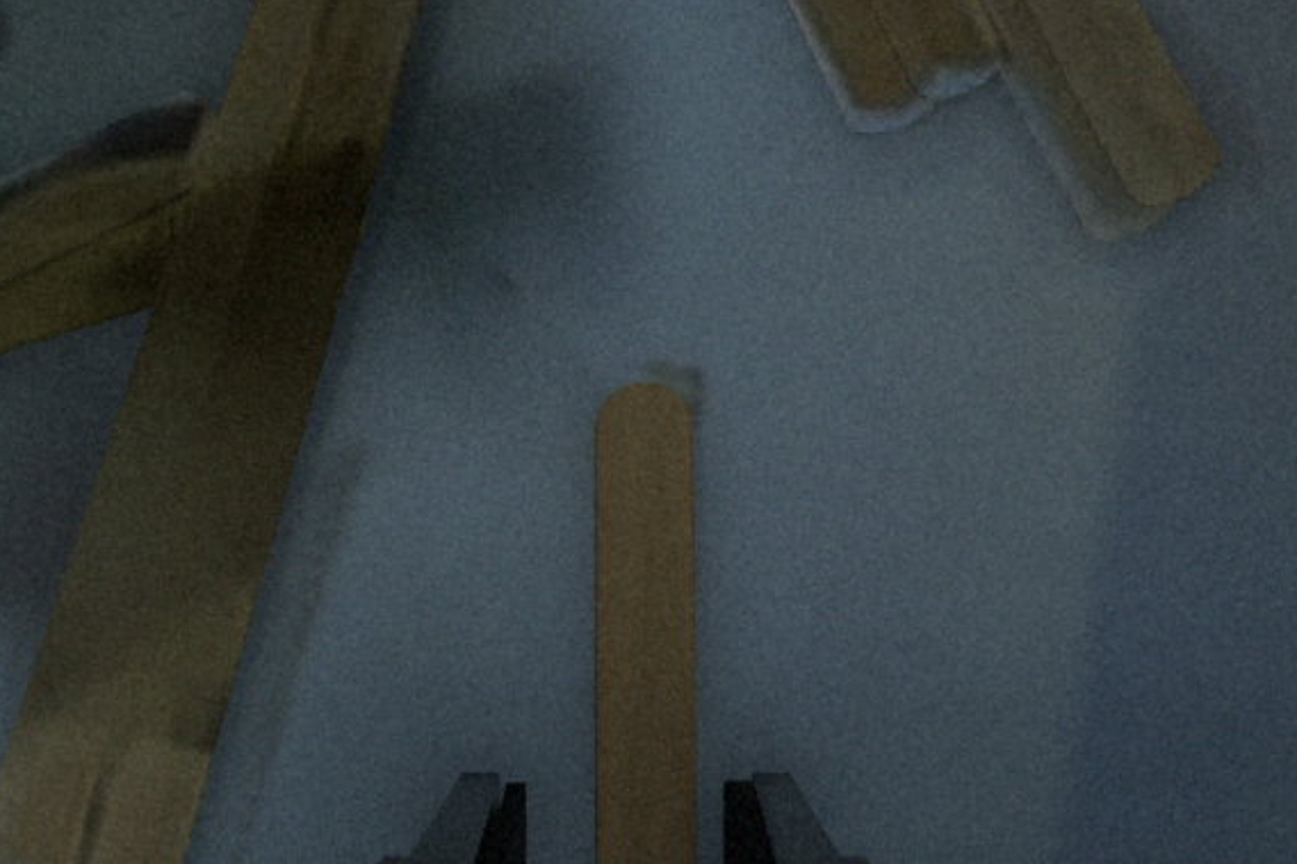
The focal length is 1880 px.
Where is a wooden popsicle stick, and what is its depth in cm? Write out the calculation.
Position in the image: (643, 630)
Edge pixels: (595, 634), (695, 634)
Apparent span = 695 - 595 = 100 px
Physical span ≈ 1.1 cm
Depth = focal length * physical span / apparent span = 1880 * 1.1 / 100 = 20.7 cm
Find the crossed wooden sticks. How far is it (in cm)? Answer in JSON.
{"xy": [96, 286], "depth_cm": 20.7}
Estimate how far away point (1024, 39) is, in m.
0.211
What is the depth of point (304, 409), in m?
0.203
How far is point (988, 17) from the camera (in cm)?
20.9
